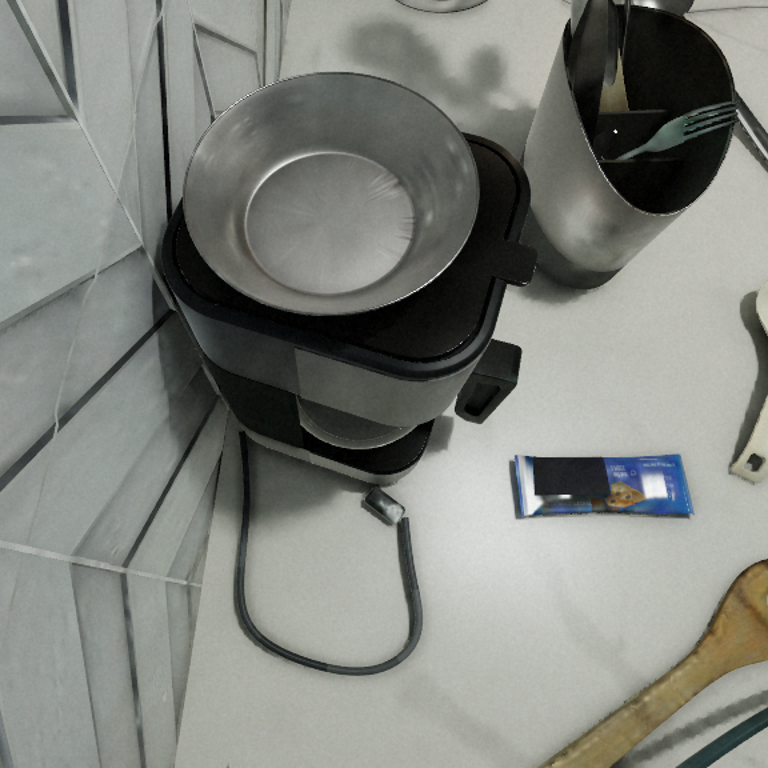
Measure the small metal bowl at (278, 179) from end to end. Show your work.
True span ≈ 13.5 cm
Edges: (182, 194), (480, 194)
Span in pixels = 480 - 182 = 298 px
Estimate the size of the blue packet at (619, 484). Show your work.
True span ≈ 13.2 cm
Edges: (518, 484), (688, 484)
Span in pixels = 688 - 518 = 170 px
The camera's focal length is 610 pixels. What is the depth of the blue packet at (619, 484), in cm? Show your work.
Depth = focal length × true span / span in pixels = 610 × 13.2 / 170 = 47.4 cm
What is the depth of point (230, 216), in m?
0.296
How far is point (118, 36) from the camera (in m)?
0.250
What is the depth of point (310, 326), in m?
0.283
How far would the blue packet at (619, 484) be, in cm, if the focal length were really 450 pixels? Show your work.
Depth = focal length × true span / span in pixels = 450 × 13.2 / 170 = 34.9 cm
